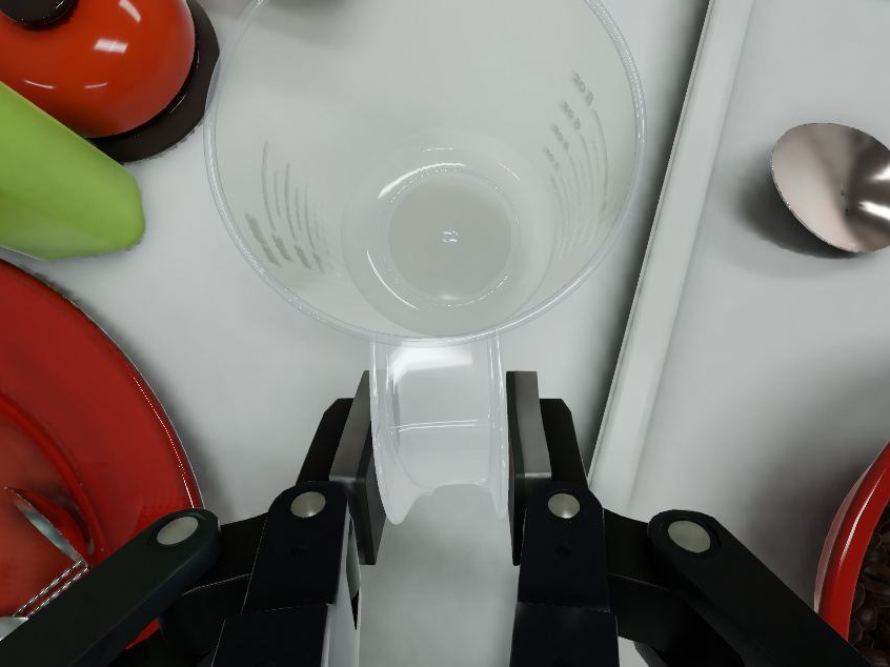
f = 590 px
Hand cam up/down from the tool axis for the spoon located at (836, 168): up
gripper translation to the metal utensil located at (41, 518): left: 133 mm, then down: 62 mm, then forward: 24 mm
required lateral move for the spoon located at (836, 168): right
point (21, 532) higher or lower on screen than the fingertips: lower
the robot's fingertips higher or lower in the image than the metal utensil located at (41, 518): higher
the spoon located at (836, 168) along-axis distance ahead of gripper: 86 mm
